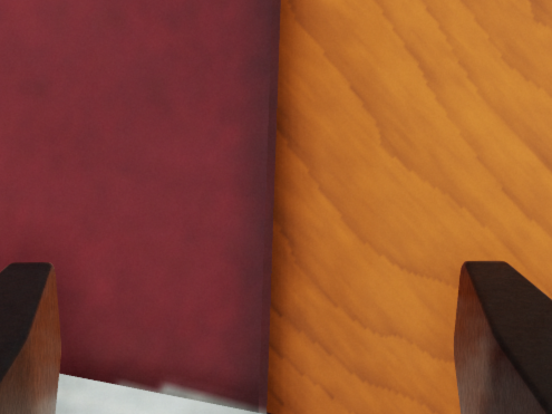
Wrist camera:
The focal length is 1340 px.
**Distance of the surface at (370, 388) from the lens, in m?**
About 0.164 metres

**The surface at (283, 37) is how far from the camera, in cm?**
About 16.7 centimetres

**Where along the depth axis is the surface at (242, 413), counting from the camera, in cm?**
About 15.0 centimetres

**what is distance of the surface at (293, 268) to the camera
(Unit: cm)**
About 16.4 centimetres

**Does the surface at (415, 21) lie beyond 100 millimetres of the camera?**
Yes

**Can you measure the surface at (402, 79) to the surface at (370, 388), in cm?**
About 3.9 centimetres

